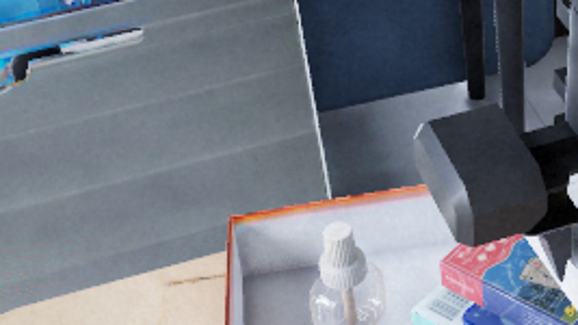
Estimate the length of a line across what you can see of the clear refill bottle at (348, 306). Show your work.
Real span ≈ 4.5 cm
Edges: (313, 319), (385, 293)
Apparent span = sqrt((385 - 313)^2 + (319 - 293)^2) = 77 px
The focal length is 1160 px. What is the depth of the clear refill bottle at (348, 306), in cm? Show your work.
Depth = focal length * real span / apparent span = 1160 * 4.5 / 77 = 67.8 cm
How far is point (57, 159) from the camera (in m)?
1.143
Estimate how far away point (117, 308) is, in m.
0.746
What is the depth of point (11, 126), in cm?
111.9
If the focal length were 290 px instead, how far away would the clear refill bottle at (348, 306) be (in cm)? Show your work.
Depth = focal length * real span / apparent span = 290 * 4.5 / 77 = 16.9 cm
